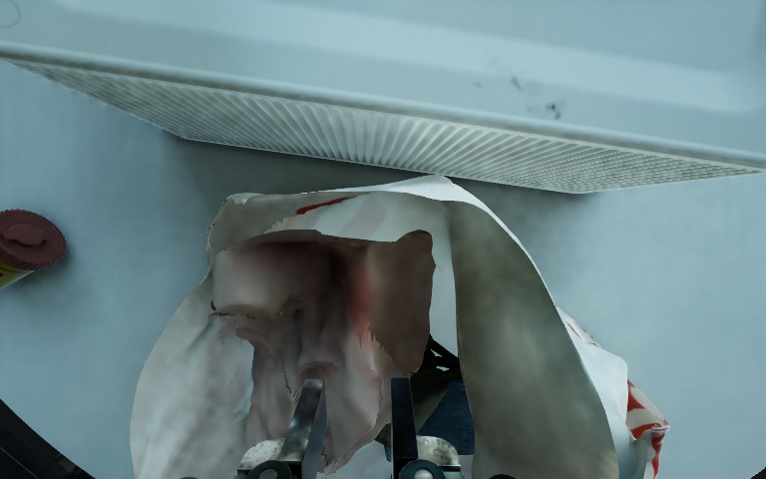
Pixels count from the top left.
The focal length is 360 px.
where's point (303, 280) from the tool tip, lateral vertical and depth
A. 43 millimeters right, 7 millimeters up and 106 millimeters forward B. 43 millimeters left, 7 millimeters up and 106 millimeters forward
Answer: B. 43 millimeters left, 7 millimeters up and 106 millimeters forward
What's the sideways correction so the jaws line up with point (548, 137)?
A. 80 millimeters right B. 80 millimeters left
Answer: A. 80 millimeters right
If the gripper were to line up with point (465, 324), would it shift left or right?
A. left B. right
Answer: B. right
Up or down, in the image from the gripper's camera, to point the fingers at point (548, 137)?
A. up B. down
Answer: A. up
From the tips of the fingers, how far forward along the approach axis is point (548, 137)?
A. 23 millimeters B. 41 millimeters C. 74 millimeters D. 13 millimeters
Answer: B. 41 millimeters
How far ahead of the fingertips is point (465, 324), measured along the gripper's pointing direction?
A. 55 millimeters B. 14 millimeters C. 109 millimeters D. 27 millimeters
Answer: A. 55 millimeters
Give the vertical distance between the gripper's pointing direction and point (465, 324) in the hand-mounted camera view.
Answer: 3 millimeters up.
